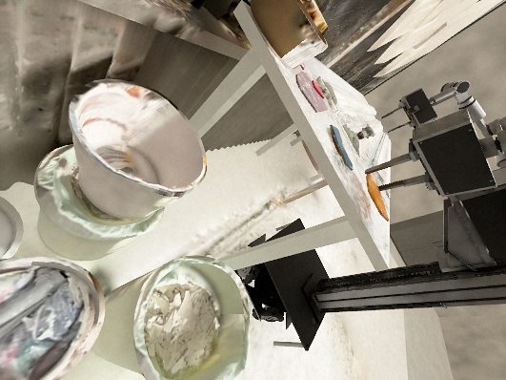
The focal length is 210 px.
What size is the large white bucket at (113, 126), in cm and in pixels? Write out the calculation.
True span ≈ 29.3 cm
Edges: (127, 81), (150, 213)
Span in pixels = sqrt((150 - 127)^2 + (213 - 81)^2) = 134 px
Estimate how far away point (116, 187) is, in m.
0.41
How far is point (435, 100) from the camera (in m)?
0.98
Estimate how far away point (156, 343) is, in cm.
47.8
